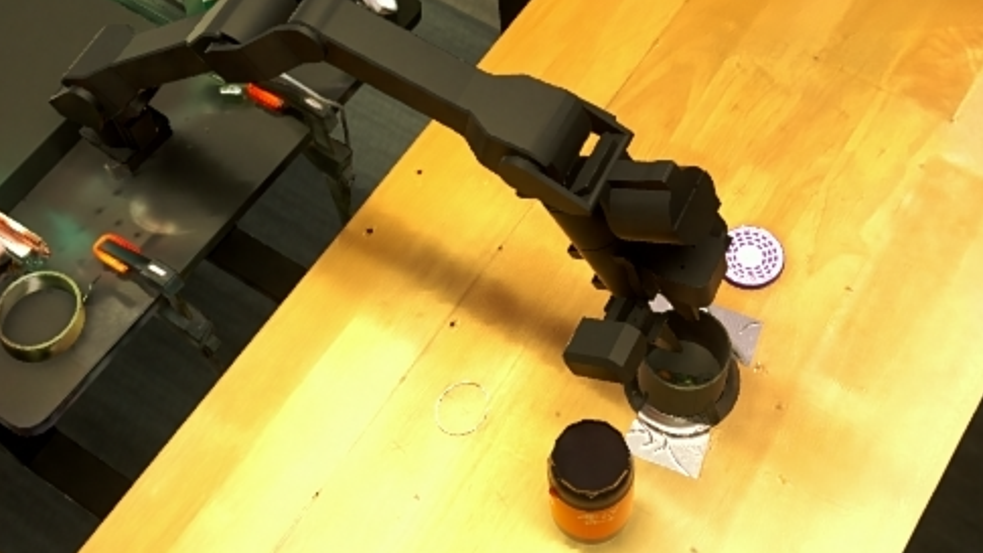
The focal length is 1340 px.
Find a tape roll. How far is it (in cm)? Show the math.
Pixel: (57, 280)
Edges: (6, 350), (74, 281)
Size in pixels = sqrt((74 - 6)**2 + (350 - 281)**2) = 97 px
Actual size ~ 8.7 cm
Distance = focal length * actual size / size in pixels = 1340 * 8.7 / 97 = 120.2 cm
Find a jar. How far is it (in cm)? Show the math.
Pixel: (594, 460)
Edges: (547, 482), (633, 482)
Size in pixels = 633 - 547 = 86 px
Actual size ~ 6.8 cm
Distance = focal length * actual size / size in pixels = 1340 * 6.8 / 86 = 106.0 cm
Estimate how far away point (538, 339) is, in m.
1.235
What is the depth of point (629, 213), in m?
0.960
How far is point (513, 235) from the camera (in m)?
1.291
